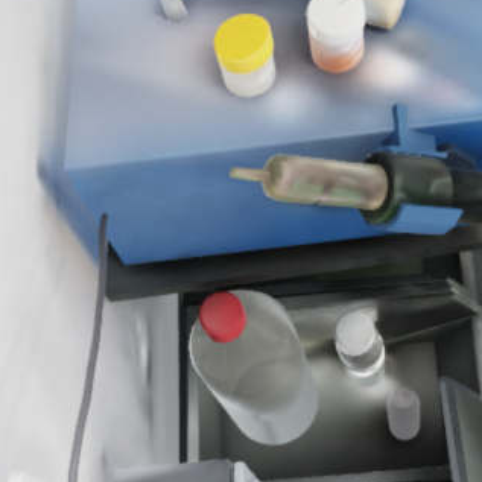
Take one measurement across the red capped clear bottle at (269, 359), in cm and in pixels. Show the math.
Real span ≈ 7.5 cm
Endpoints: (217, 399), (299, 337)
Span in the image = √((299 - 217)² + (399 - 337)²) = 103 px
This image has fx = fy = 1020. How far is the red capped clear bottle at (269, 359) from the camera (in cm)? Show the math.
Distance from the camera = focal length × real span / span in the image = 1020 × 7.5 / 103 = 74.3 cm
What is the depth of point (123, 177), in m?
0.564
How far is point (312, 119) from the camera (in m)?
0.552
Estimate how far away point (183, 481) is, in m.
0.599
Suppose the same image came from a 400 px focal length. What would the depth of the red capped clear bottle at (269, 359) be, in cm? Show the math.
Distance from the camera = focal length × real span / span in the image = 400 × 7.5 / 103 = 29.1 cm
